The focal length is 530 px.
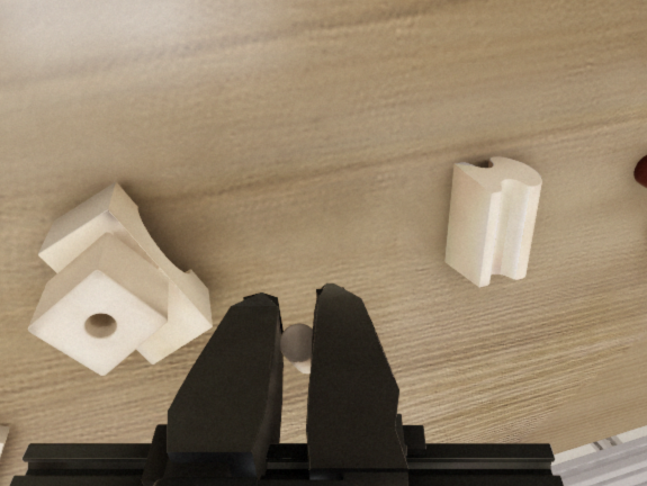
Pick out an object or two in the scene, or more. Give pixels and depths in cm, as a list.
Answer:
- wooden cube (83,326): 17.1 cm
- grooved wooden block (502,235): 24.0 cm

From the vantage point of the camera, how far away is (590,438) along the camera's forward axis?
368 millimetres

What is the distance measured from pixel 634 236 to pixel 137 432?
0.287m

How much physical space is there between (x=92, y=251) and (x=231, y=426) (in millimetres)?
112

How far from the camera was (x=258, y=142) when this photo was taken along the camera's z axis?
0.720 feet

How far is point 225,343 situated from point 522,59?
19.2cm

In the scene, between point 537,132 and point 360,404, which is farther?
point 537,132

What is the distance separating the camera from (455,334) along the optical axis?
0.294 metres

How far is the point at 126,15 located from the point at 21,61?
1.55 inches

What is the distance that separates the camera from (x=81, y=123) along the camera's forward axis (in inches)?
7.88

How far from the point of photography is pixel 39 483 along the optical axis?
97 millimetres

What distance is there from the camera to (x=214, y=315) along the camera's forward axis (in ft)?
0.821

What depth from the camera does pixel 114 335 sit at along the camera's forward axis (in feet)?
0.572

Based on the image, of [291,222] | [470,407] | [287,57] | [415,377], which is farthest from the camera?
[470,407]

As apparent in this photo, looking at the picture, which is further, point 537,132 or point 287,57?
point 537,132

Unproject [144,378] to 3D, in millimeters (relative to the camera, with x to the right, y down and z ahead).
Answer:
(-85, 65, 256)

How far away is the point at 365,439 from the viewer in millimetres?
93

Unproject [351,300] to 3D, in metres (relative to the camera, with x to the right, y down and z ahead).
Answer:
(0.006, 0.013, 0.121)
